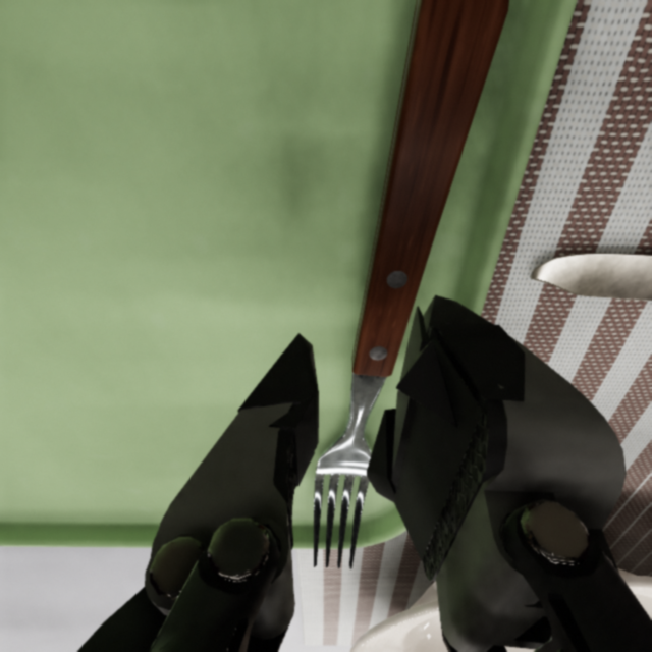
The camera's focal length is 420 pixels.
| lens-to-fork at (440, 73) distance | 8 cm |
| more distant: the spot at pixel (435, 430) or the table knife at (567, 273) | the table knife at (567, 273) |
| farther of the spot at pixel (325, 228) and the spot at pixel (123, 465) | the spot at pixel (123, 465) |
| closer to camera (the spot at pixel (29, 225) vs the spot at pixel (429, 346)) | the spot at pixel (429, 346) |
